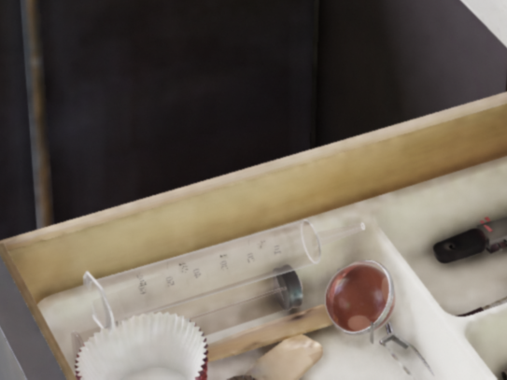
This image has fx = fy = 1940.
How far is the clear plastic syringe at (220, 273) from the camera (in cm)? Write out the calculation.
True size: about 14.2 cm
Edges: (90, 304), (321, 250)
Size in pixels = sqrt((321 - 90)^2 + (304 - 250)^2) = 237 px
Depth = focal length * true size / size in pixels = 1940 * 14.2 / 237 = 116.2 cm
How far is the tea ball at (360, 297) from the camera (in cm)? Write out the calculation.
True size: about 4.8 cm
Edges: (343, 332), (378, 262)
Size in pixels = sqrt((378 - 343)^2 + (332 - 262)^2) = 78 px
Depth = focal length * true size / size in pixels = 1940 * 4.8 / 78 = 119.4 cm
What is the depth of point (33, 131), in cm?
145.9
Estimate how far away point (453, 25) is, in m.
1.36
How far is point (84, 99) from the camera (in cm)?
150.8
